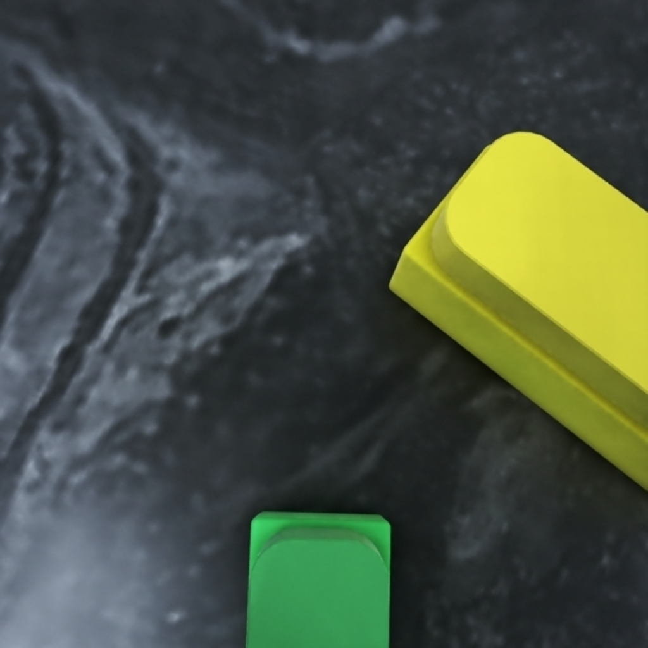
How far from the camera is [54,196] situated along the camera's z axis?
204 millimetres

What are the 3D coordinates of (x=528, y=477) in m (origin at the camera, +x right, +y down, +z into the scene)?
(0.051, 0.038, 0.194)

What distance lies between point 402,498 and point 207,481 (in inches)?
1.92

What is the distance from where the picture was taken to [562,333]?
0.144m

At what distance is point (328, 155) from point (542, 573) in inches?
4.72

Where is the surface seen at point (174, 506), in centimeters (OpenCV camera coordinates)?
(-3.7, 4.5, 19.2)

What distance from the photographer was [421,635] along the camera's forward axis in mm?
188

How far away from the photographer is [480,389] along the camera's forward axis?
0.646ft

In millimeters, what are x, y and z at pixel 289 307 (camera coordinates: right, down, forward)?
(-9, -4, 200)

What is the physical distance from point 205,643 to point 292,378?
2.67 inches

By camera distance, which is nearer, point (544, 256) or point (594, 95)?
point (544, 256)

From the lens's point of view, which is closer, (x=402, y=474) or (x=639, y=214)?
(x=639, y=214)

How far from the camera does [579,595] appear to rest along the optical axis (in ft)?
0.621

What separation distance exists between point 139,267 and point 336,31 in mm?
84

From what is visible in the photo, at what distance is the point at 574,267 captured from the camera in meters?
0.143

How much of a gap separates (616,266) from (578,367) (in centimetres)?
2.3

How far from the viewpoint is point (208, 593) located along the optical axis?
0.189 m

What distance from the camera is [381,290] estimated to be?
201 mm

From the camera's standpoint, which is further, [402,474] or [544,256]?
[402,474]

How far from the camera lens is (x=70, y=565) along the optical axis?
0.190m

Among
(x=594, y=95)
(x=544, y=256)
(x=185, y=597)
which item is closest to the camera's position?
(x=544, y=256)

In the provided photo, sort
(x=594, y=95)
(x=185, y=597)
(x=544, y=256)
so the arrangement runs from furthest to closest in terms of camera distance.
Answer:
(x=594, y=95) → (x=185, y=597) → (x=544, y=256)

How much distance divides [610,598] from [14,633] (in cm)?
14.6
